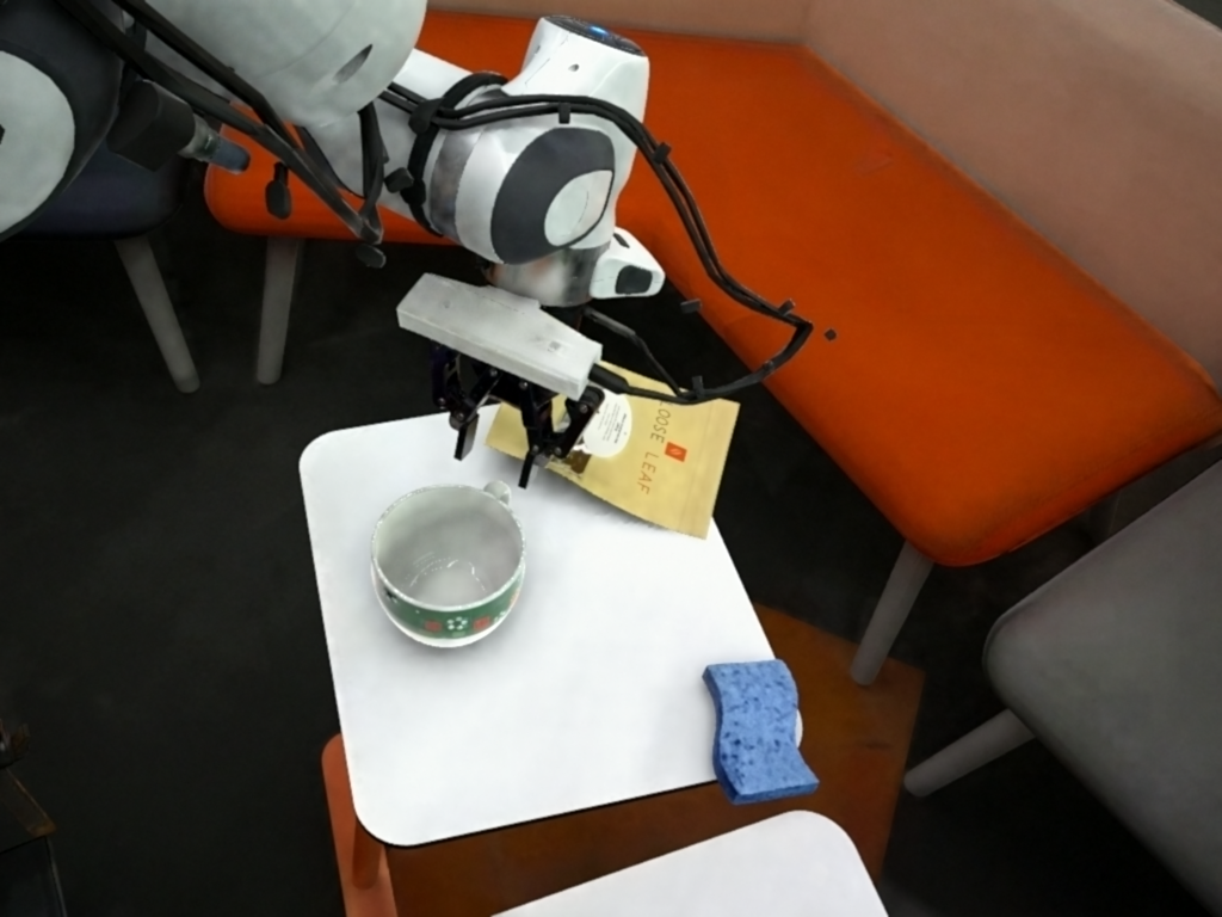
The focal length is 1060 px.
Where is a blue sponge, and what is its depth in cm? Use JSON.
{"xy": [764, 732], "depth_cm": 83.2}
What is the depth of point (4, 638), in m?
1.493
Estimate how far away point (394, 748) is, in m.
0.807
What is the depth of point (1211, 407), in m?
1.491
